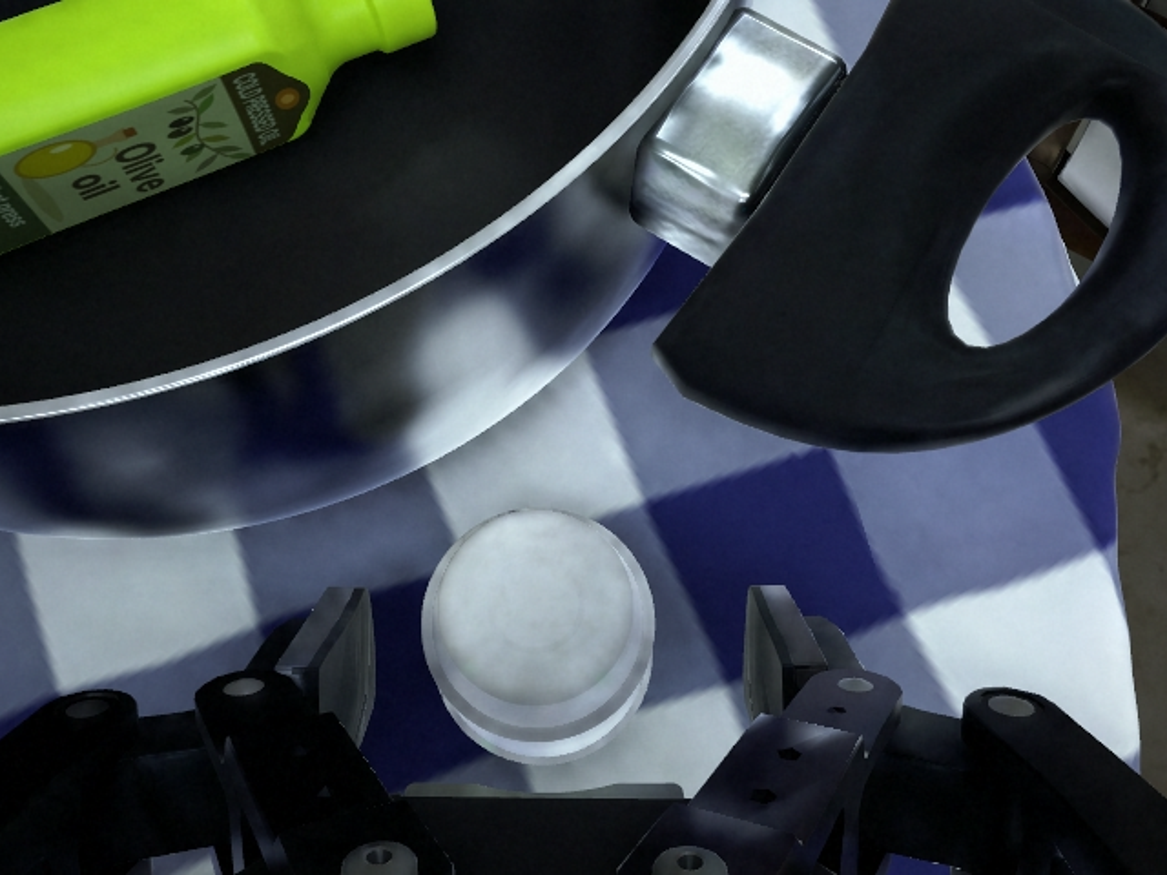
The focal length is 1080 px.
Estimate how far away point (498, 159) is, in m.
0.26
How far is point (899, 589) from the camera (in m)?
0.23
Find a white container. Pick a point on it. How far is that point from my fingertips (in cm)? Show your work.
Where the fingertips would meet: at (560, 622), depth: about 19.3 cm
White container: at (538, 677), depth: about 15.6 cm
Forward = object depth - fingertip depth = 15.6 - 19.3 = -3.7 cm
Right of the fingertips: about -0.2 cm
Down from the fingertips: about 0.2 cm
Distance = sqrt(forward^2 + right^2 + down^2) = sqrt((-3.7)^2 + (-0.2)^2 + 0.2^2) = 3.7 cm
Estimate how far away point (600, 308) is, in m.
0.20
